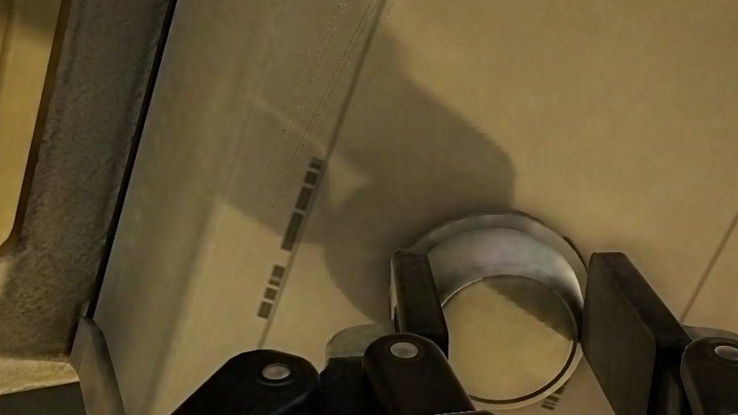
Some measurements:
true distance point (443, 366) to point (173, 248):
10 cm
true distance point (283, 176) to point (28, 238):
8 cm
true distance point (133, 89) to point (517, 28):
10 cm
point (28, 238) depth (from camera):
22 cm
closer one (point (133, 89), point (517, 28)):
point (517, 28)
sensor-to-point (443, 366) distance:
12 cm
distance from camera to point (21, 327):
23 cm
